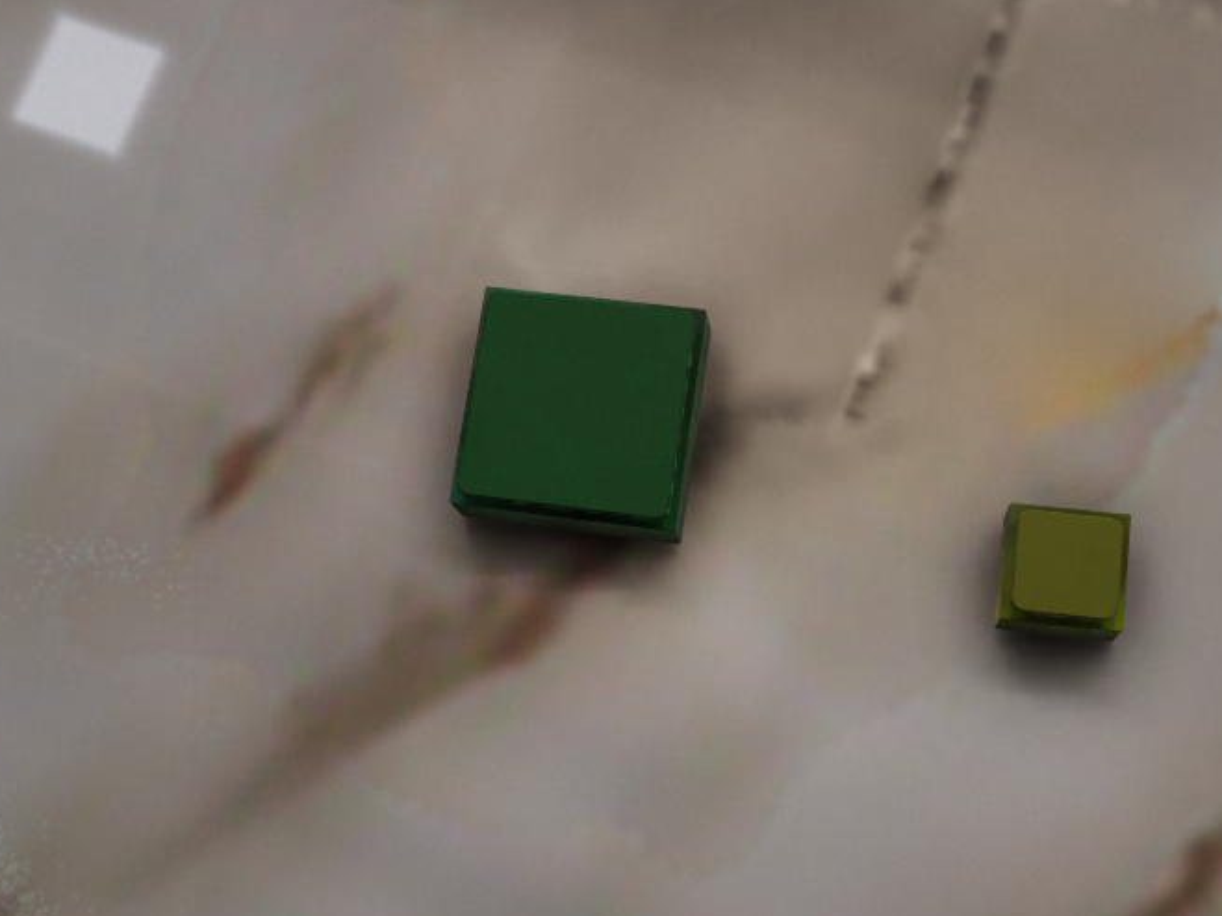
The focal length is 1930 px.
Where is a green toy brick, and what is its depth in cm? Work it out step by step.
Position in the image: (542, 386)
Opposite edges: (564, 530), (597, 298)
Size in pixels = √((597 − 564)² + (530 − 298)²) = 234 px
Physical size ≈ 3.3 cm
Depth = focal length × physical size / size in pixels = 1930 × 3.3 / 234 = 27.2 cm
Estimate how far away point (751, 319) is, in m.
0.278
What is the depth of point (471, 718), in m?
0.270
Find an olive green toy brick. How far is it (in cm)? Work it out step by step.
Position in the image: (1041, 553)
Opposite edges: (999, 565), (1127, 578)
Size in pixels = √((1127 − 999)² + (578 − 565)²) = 129 px
Physical size ≈ 1.6 cm
Depth = focal length × physical size / size in pixels = 1930 × 1.6 / 129 = 23.9 cm
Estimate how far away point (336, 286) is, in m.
0.288
